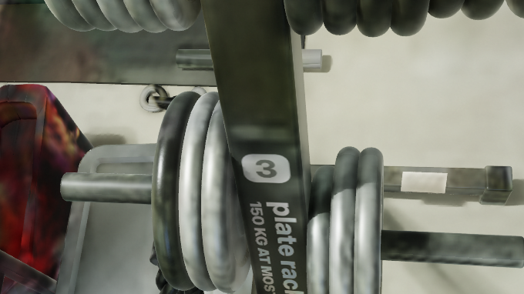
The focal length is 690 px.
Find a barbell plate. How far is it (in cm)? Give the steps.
Pixel: (194, 265)
Endpoints: (196, 286), (199, 97)
Span in the image = √((199 - 196)² + (286 - 97)²) = 189 px
Actual span ≈ 14.5 cm
Distance = focal length · actual span / span in the image = 690 · 14.5 / 189 = 52.9 cm
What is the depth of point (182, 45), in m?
1.591
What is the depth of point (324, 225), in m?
0.526
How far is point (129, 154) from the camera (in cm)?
109.6
